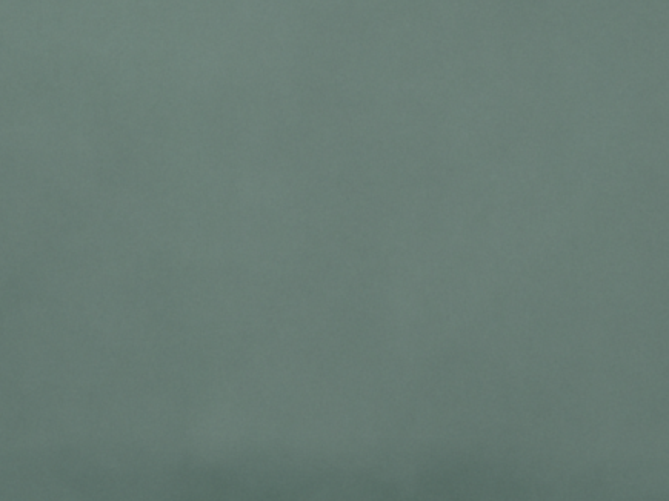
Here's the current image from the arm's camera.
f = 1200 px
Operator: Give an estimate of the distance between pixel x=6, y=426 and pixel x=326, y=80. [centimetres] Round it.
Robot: 4 centimetres.
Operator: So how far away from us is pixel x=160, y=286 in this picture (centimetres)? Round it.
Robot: 9 centimetres.
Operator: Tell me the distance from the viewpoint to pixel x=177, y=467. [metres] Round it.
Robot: 0.10 metres.
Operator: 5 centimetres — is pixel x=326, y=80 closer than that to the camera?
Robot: No.
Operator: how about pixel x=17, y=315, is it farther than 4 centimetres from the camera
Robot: Yes.
